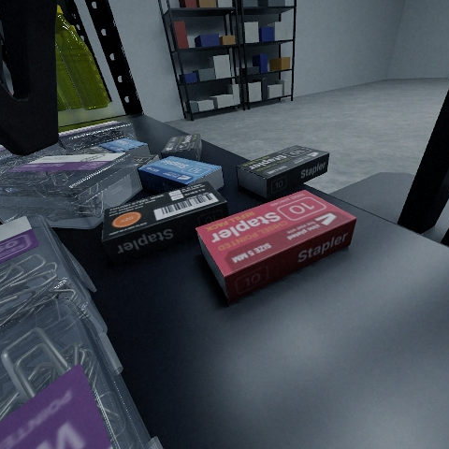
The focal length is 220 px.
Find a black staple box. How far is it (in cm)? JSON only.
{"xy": [261, 175], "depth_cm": 11.4}
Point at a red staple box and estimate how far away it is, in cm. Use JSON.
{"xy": [266, 238], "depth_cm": 7.2}
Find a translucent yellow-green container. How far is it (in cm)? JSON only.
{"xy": [91, 89], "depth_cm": 75.1}
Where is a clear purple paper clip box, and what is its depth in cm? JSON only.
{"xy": [71, 137], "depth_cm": 19.9}
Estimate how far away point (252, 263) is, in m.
0.063
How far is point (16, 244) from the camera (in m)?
0.063
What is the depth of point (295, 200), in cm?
9.0
